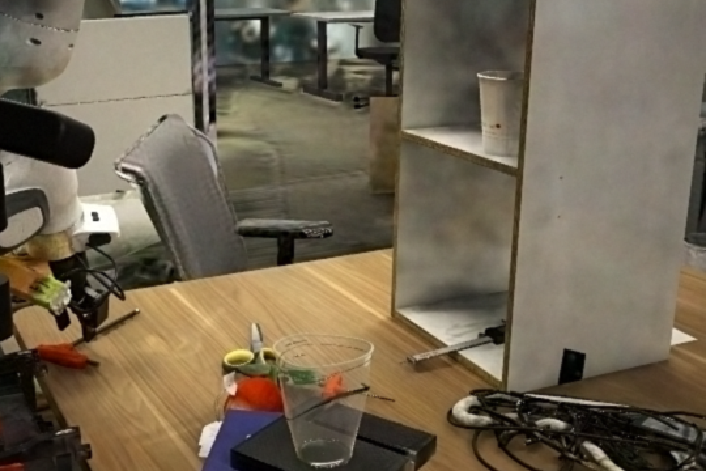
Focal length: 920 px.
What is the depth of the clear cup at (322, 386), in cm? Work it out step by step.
True size ≈ 13.0 cm
Edges: (322, 333), (322, 468)
Size in pixels = 468 - 333 = 135 px
Depth = focal length × true size / size in pixels = 920 × 13.0 / 135 = 88.6 cm
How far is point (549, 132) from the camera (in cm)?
116.1
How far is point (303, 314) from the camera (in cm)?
152.6
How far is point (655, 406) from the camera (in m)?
1.221
